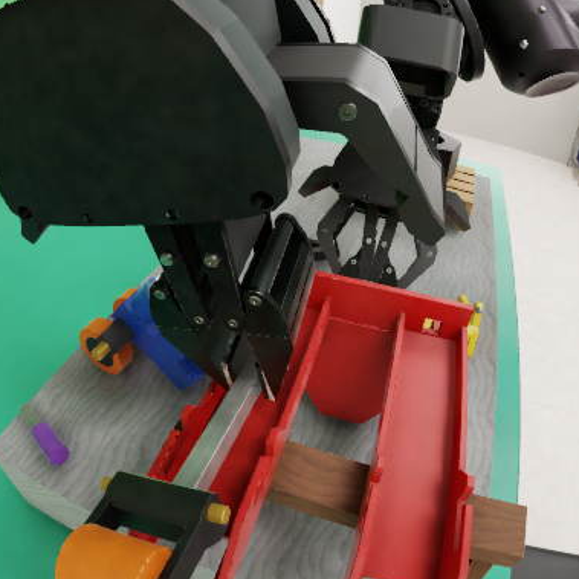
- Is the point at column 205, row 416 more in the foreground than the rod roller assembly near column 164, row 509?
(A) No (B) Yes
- (A) No
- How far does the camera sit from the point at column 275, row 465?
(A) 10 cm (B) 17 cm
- (B) 17 cm
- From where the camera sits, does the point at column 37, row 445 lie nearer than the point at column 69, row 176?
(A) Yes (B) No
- (B) No
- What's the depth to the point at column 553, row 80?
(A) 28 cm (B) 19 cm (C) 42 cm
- (A) 28 cm
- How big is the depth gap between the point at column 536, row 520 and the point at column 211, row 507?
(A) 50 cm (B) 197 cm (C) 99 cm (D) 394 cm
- (C) 99 cm
